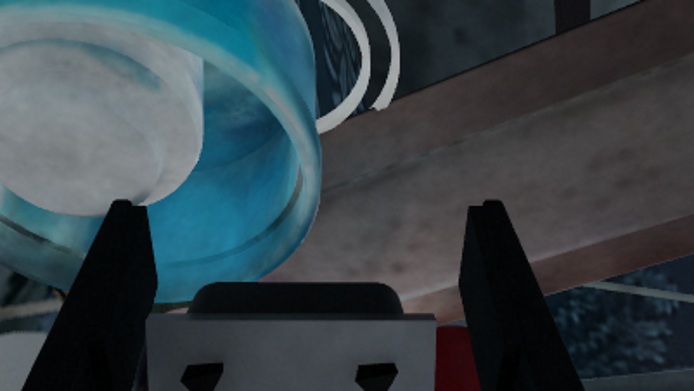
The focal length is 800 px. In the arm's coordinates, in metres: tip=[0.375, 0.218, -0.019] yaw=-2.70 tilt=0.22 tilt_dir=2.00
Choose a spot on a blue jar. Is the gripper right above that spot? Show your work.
Blue jar: pixel (116, 56)
Where the gripper would land: (308, 197)
Gap right in the image ≈ -0.041 m
Gap up in the image ≈ 0.031 m
Image right, in the arm's axes = (cos(yaw), sin(yaw)) = (cos(-2.70), sin(-2.70)) = (-0.904, -0.427)
Image up, in the arm's axes = (-sin(yaw), cos(yaw)) = (0.427, -0.904)
Move = gap right × image right + gap up × image up = -0.041 × (-0.904, -0.427) + 0.031 × (0.427, -0.904) = (0.050, -0.011) m
Goal = tip + move = (0.375, 0.218) + (0.050, -0.011) = (0.425, 0.207) m
Distance to move = √(0.050² + (-0.011)²) = 0.051 m
Lined up (within 0.02 m)? 0.051 ≥ 0.02, so no
